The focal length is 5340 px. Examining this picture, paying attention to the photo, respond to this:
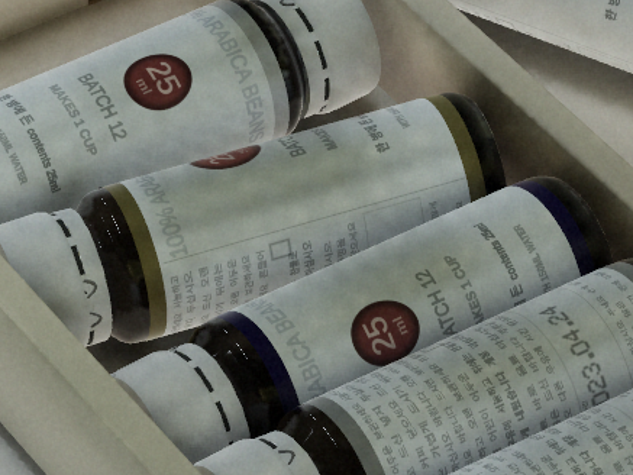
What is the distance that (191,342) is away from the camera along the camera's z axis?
783 millimetres

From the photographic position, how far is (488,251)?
789 millimetres

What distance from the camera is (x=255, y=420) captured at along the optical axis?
2.537 ft

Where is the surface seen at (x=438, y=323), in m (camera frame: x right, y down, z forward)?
(0.018, 0.013, 0.784)

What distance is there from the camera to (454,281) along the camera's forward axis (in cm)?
78.6

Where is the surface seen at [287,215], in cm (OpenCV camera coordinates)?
(-0.4, -0.3, 80.1)

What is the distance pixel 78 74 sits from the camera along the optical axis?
2.697ft

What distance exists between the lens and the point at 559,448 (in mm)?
755

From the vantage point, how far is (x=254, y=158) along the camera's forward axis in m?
0.806

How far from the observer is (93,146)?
2.678 feet

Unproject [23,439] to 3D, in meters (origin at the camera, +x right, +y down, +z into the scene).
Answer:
(-0.043, 0.030, 0.791)

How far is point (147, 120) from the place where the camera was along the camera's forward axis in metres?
0.820
